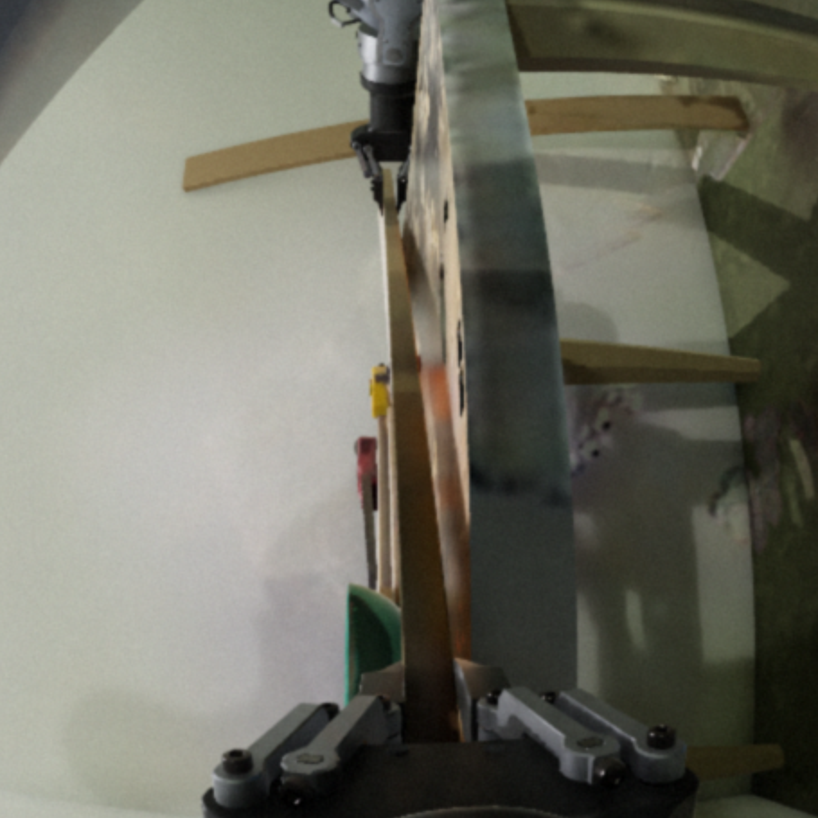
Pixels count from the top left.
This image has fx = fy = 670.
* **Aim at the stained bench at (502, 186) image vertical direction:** up
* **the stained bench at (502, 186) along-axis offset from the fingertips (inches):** 3
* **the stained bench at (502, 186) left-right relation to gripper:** right
